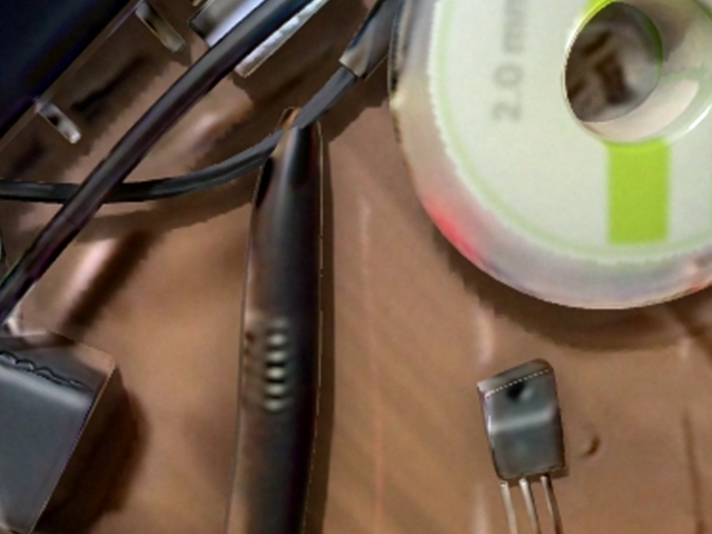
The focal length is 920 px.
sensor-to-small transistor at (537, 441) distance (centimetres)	14.2
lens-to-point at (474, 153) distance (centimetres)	11.9
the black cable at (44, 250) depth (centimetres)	11.9
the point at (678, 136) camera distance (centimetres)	12.1
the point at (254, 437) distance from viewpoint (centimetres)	13.2
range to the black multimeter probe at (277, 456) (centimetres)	13.2
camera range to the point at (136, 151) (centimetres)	11.8
